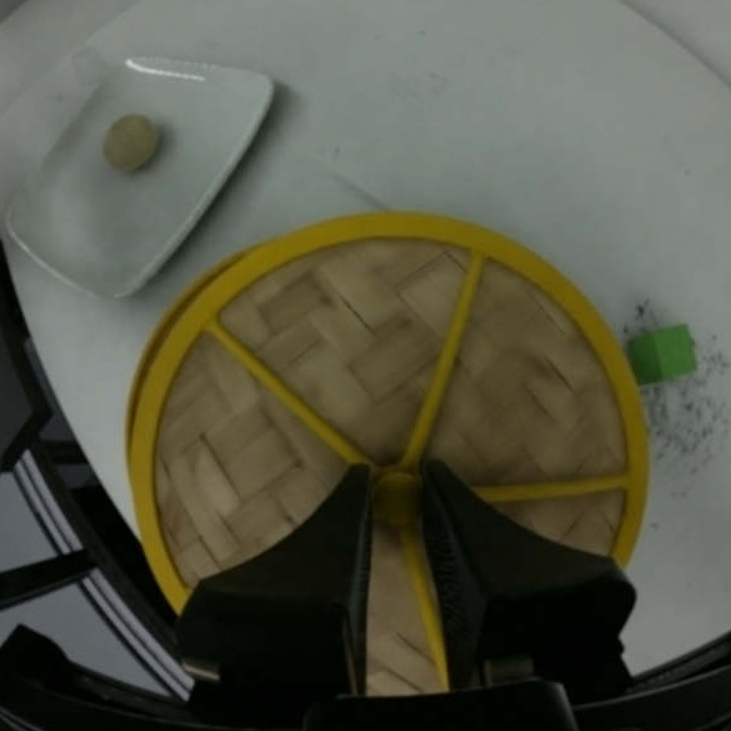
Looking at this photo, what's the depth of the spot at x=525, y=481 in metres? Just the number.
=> 0.126
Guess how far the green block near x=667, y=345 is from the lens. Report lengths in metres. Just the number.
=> 0.210
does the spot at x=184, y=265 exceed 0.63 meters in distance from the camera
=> nope
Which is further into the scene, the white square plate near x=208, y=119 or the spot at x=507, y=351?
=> white square plate near x=208, y=119
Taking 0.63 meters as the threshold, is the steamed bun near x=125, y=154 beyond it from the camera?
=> nope
